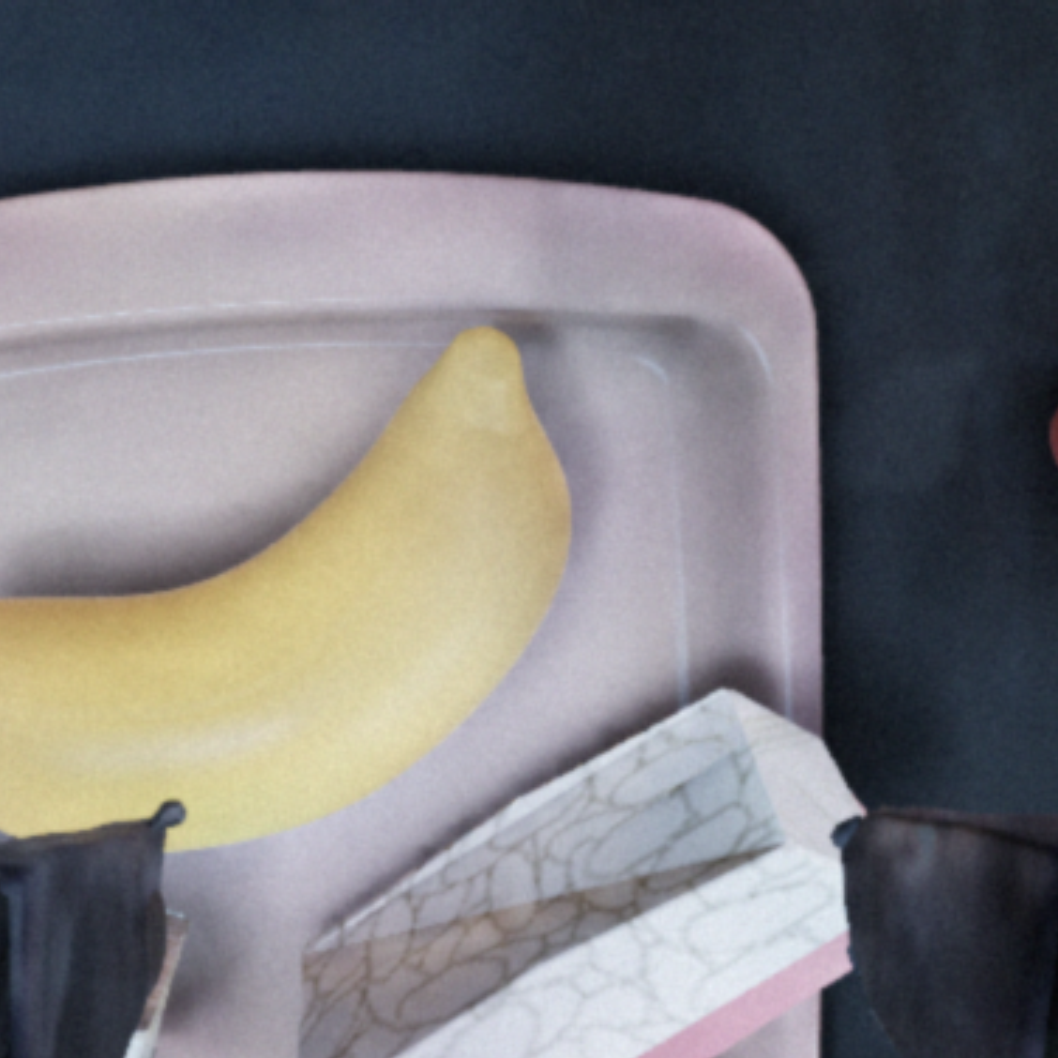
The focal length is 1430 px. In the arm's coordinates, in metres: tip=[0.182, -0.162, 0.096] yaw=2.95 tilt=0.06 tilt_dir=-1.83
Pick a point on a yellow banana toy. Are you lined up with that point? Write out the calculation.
Yellow banana toy: pixel (111, 718)
Going straight down, the gripper lands at: (475, 626)
Offset right in the picture ≈ -0.042 m
Offset up in the picture ≈ -0.010 m
Picture right, in the arm's axes = (cos(yaw), sin(yaw)) = (cos(2.95), sin(2.95)) = (-0.982, 0.190)
Picture up, in the arm's axes = (-sin(yaw), cos(yaw)) = (-0.190, -0.982)
Move = offset right * picture right + offset up * picture up = -0.042 * (-0.982, 0.190) + (-0.010) * (-0.190, -0.982) = (0.043, 0.002) m
Target = tip + move = (0.182, -0.162) + (0.043, 0.002) = (0.225, -0.160) m
Length of the move = sqrt(0.043^2 + 0.002^2) = 0.043 m
Lined up (within 0.02 m)? 0.043 >= 0.02, so no
